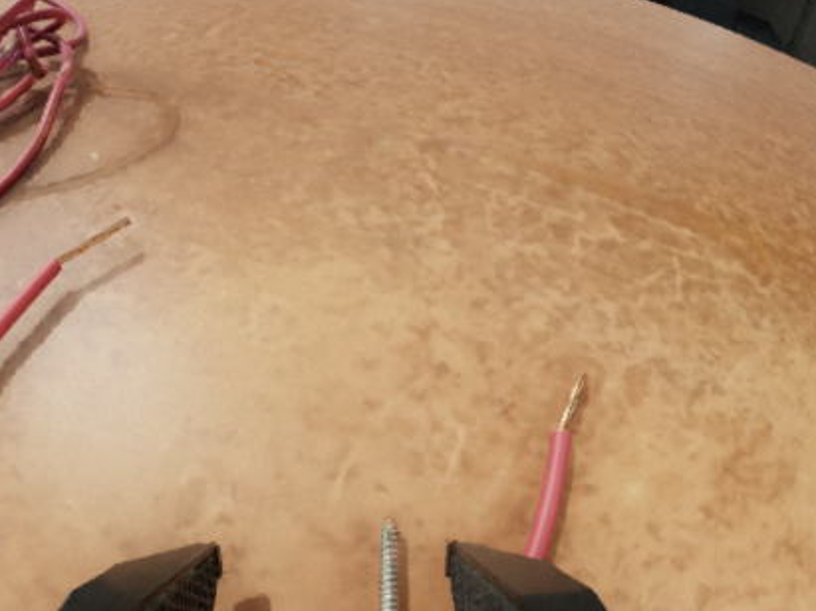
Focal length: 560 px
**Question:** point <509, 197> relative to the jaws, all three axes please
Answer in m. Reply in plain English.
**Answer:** Roughly 0.044 m right, 0.051 m up and 0.064 m forward.

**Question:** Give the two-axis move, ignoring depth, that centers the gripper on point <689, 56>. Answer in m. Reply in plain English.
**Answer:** Move the gripper 0.150 m right and 0.115 m up.

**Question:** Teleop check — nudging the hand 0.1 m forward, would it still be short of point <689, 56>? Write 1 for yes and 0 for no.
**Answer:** 1

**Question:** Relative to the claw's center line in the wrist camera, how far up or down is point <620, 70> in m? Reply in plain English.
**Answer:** Jog 0.100 m up.

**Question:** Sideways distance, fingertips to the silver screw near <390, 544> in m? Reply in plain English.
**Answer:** Close to 0.010 m right.

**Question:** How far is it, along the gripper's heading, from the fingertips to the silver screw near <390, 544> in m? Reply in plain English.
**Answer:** Something like 0.006 m.

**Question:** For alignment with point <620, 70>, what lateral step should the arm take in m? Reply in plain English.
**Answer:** Roughly 0.105 m right for point <620, 70>.

